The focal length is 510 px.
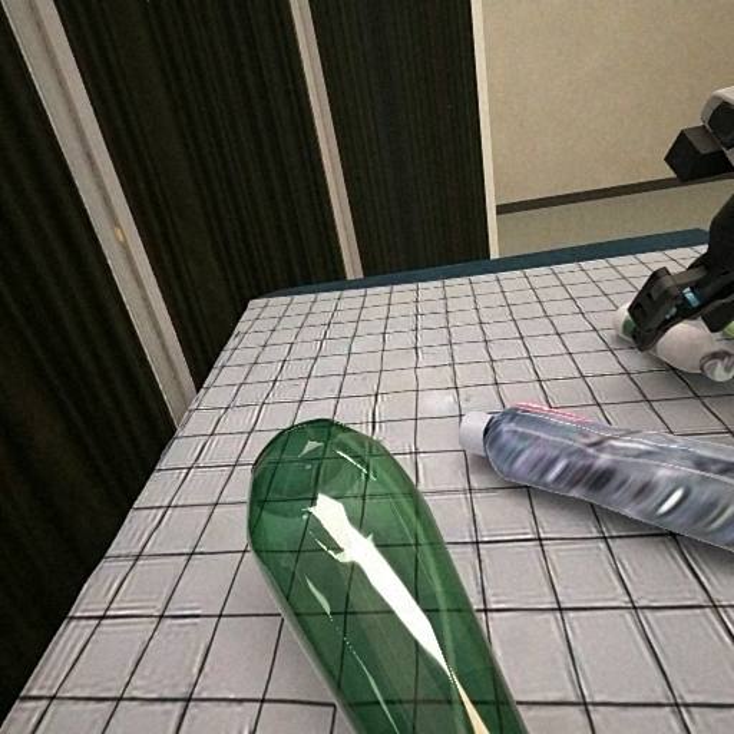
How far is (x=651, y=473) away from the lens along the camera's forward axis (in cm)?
29.3

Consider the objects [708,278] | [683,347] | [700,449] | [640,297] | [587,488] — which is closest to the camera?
[700,449]

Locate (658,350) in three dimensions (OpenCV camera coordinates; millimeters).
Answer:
(266, -15, 467)

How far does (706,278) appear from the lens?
0.368 metres

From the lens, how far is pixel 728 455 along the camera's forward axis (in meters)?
0.286

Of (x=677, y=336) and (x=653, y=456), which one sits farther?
(x=677, y=336)

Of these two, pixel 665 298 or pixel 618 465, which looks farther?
pixel 665 298

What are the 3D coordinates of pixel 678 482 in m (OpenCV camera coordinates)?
(0.173, 0.064, 0.284)

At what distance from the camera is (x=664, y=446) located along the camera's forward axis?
301 mm

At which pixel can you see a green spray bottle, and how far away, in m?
(313, 522), 0.240 m

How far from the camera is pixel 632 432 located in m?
0.320

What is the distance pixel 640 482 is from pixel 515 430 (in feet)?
0.258

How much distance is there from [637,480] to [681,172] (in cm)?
22.2

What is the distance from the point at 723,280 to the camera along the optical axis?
369 millimetres

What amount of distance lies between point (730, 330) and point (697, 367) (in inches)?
3.57

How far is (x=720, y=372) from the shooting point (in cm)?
41.9

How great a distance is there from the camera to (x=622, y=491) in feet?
0.993

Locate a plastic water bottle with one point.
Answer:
(700,505)

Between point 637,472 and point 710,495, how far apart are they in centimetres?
3.6
